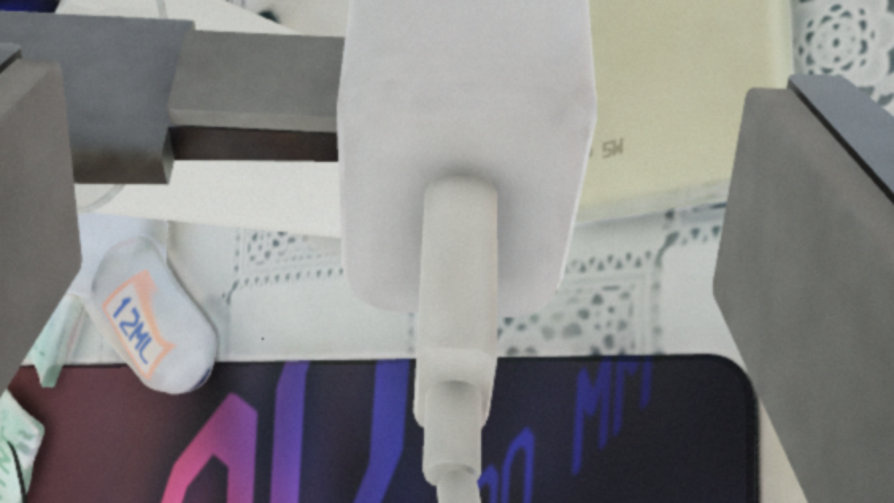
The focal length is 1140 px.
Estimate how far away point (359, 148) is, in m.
0.117
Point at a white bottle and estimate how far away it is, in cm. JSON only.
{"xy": [183, 353], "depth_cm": 47.8}
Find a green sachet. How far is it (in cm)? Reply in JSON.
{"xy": [10, 424], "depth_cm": 59.7}
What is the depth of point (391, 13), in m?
0.116
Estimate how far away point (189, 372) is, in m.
0.482
